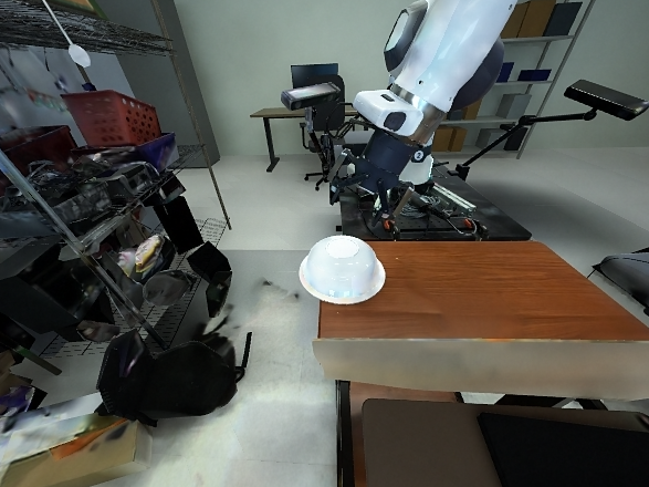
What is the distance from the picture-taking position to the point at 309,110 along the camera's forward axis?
617mm

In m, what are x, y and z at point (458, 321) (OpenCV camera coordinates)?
(0.254, 0.149, 0.429)

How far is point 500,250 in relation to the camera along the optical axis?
59.4 cm

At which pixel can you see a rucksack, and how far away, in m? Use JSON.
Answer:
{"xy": [180, 392], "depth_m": 0.867}

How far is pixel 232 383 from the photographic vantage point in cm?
98.7

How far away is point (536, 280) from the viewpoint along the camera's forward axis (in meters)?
0.507

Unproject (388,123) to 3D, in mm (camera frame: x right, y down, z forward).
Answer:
(82, -153, 290)

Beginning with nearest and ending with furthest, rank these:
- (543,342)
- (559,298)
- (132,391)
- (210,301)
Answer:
(543,342) < (559,298) < (132,391) < (210,301)

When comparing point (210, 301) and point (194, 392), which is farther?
point (210, 301)

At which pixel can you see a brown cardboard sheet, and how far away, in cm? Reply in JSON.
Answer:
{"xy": [533, 375], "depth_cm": 32.7}

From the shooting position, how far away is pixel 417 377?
0.367 meters

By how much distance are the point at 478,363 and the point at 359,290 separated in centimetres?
22.7

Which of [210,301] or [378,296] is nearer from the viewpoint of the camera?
[378,296]

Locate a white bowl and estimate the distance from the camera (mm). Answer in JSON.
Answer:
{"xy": [336, 273], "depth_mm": 462}

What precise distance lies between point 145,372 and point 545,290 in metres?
1.320

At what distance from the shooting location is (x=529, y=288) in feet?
1.608

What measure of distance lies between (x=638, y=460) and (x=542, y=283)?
0.287m

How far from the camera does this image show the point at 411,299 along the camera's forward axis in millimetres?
473

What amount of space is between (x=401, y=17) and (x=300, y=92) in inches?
12.01

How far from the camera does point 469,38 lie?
0.817 feet
